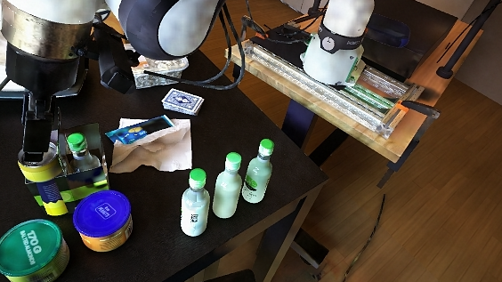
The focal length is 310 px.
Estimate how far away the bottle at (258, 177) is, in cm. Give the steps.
Actual size ≈ 4.6 cm
Opposite edges: (246, 174), (269, 180)
Apparent size = √((269 - 246)² + (180 - 174)²) = 24 px
Depth = focal length × actual size / apparent size = 310 × 4.6 / 24 = 59.4 cm
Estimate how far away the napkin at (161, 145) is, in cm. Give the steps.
Actual size ≈ 16.9 cm
Opposite edges: (114, 147), (191, 144)
Apparent size = √((191 - 114)² + (147 - 144)²) = 77 px
Depth = focal length × actual size / apparent size = 310 × 16.9 / 77 = 68.0 cm
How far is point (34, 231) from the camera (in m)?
0.484
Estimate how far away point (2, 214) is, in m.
0.555
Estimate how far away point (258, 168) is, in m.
0.594
